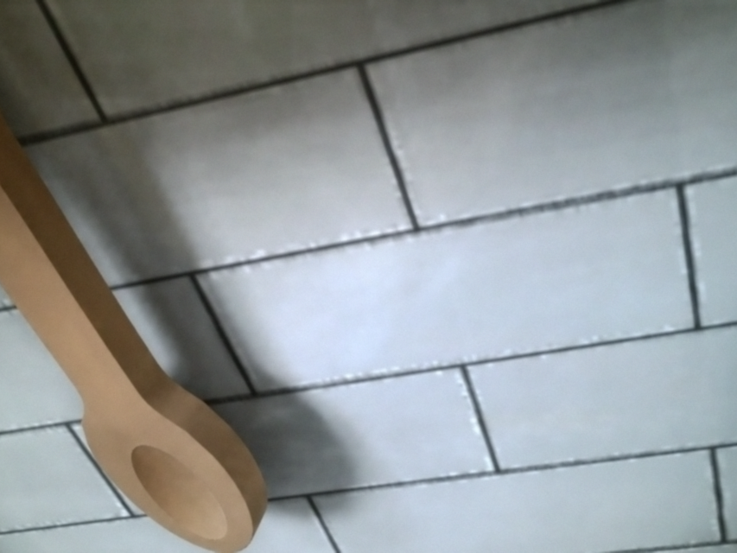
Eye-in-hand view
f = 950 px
Of point (542, 244) and point (160, 354), the one sitting further away is point (160, 354).
Of point (616, 105) and point (498, 479), the one in front from the camera's view is point (616, 105).
From the lens, point (72, 130) is about 17.7 cm away.
